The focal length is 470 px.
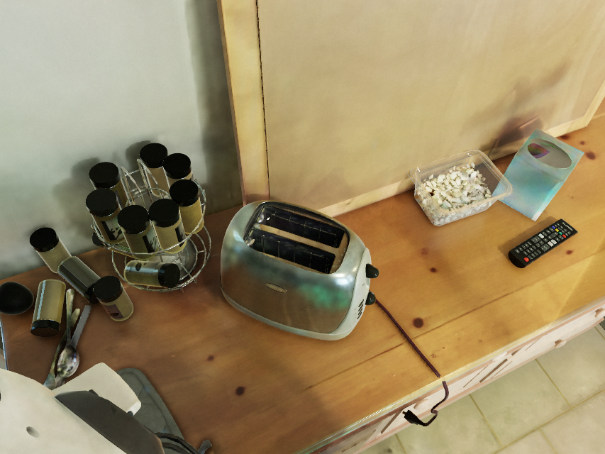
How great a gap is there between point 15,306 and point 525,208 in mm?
1013

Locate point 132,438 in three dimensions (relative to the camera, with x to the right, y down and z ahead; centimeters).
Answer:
(-12.7, 15.8, 35.0)

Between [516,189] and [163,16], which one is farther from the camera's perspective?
[516,189]

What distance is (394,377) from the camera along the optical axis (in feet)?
2.629

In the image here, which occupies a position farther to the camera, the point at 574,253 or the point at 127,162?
the point at 574,253

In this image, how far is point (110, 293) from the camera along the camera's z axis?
76.6 centimetres

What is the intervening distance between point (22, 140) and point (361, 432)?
921 millimetres

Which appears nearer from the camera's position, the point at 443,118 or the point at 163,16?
the point at 163,16

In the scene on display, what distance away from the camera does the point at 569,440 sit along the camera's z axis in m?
1.613

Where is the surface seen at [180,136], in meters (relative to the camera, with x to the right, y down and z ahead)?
(-0.213, -0.158, 0.813)

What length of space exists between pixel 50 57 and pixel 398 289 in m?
0.683

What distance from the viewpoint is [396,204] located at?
1.022m

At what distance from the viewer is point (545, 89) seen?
3.248 feet

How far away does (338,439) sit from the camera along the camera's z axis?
984 millimetres

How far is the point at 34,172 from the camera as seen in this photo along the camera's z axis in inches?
29.13

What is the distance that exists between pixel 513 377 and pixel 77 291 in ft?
5.061

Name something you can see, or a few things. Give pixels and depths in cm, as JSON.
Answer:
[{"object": "blue tissue box", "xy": [540, 167], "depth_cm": 92.9}, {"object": "silver toaster", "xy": [284, 278], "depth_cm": 71.0}, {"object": "spoon", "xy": [66, 359], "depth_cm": 78.6}]

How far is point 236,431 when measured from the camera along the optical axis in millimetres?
739
